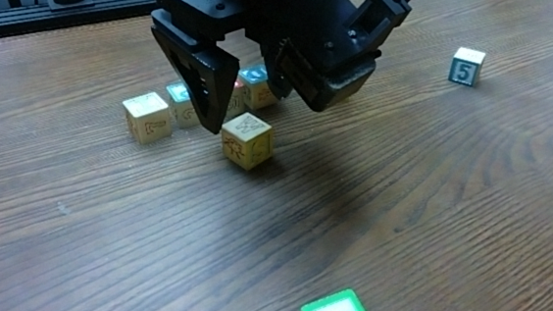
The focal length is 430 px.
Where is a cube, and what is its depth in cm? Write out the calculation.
Pixel: (242, 131)
Edge pixels: (236, 117), (259, 163)
Apparent size = √((259 − 236)² + (163 − 117)²) = 51 px
Real size ≈ 4.2 cm
Distance from the camera = focal length × real size / apparent size = 430 × 4.2 / 51 = 35.4 cm
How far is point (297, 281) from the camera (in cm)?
26.3
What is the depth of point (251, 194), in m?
0.323
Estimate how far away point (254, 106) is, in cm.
41.6
